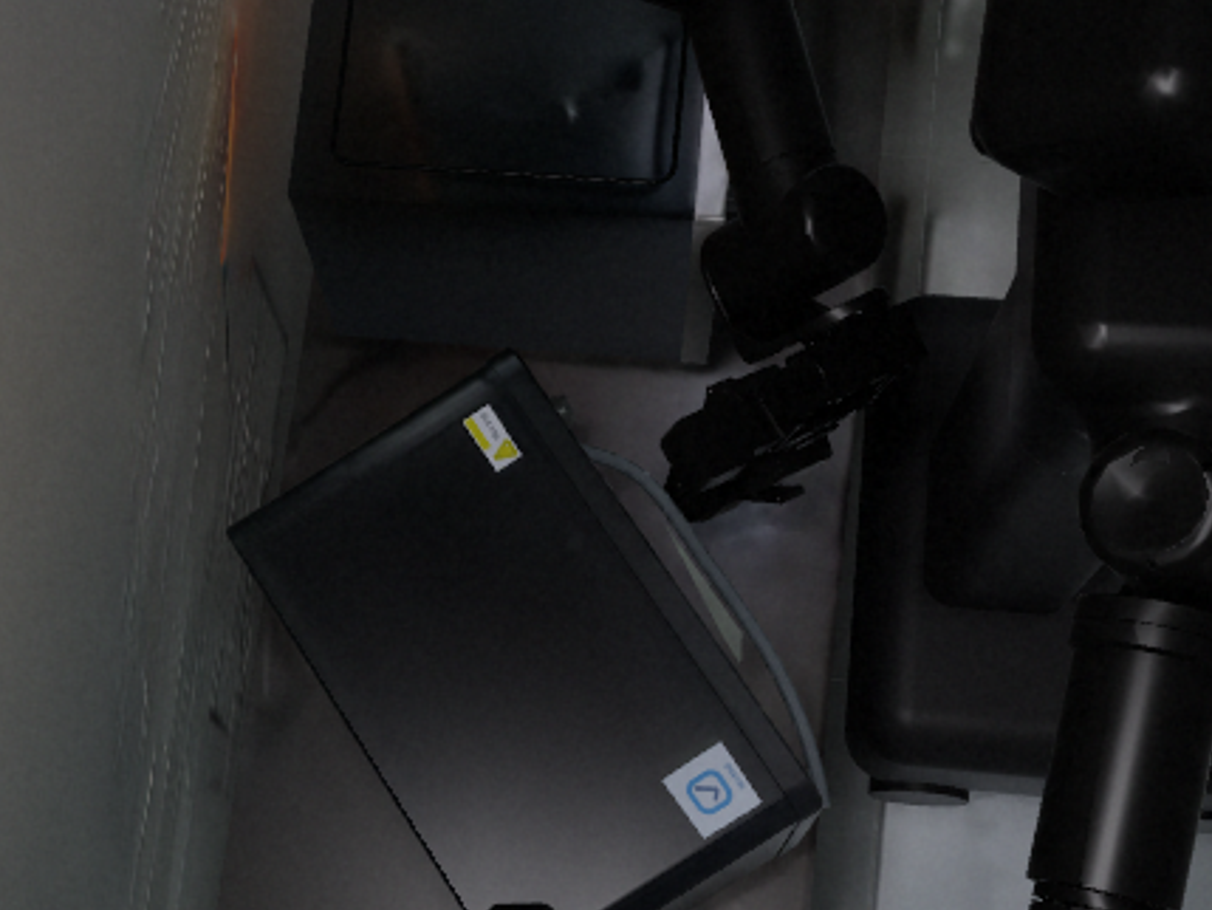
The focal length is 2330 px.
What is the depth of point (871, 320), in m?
1.590
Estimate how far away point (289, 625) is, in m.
1.750
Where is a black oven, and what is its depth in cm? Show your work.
Pixel: (433, 552)
Edges: (392, 421), (697, 905)
Size in the image = √((697 − 392)² + (905 − 421)²) = 572 px
Actual size ≈ 42.6 cm
Depth = focal length × actual size / size in the image = 2330 × 42.6 / 572 = 173.5 cm
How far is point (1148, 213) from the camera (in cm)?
132.1
